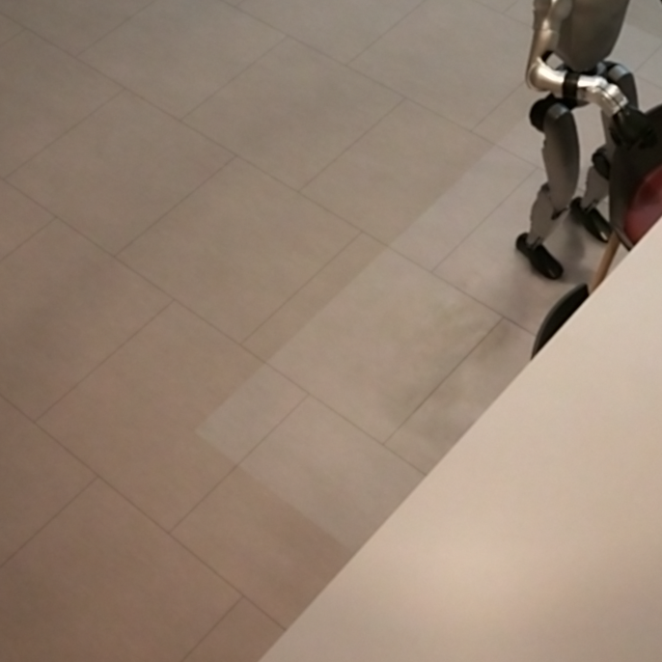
Input: Estimate how far from the lens the point at (289, 519) is. (Unit: feet) Leave out the unit.
Output: 10.8
Input: Give an estimate of the distance between the point at (614, 226) and the point at (601, 435). (Unit: feet) Leave out the unit.
Output: 2.8
Input: The point at (145, 201) is less than 22 feet from camera, true? True or false?
Output: True.
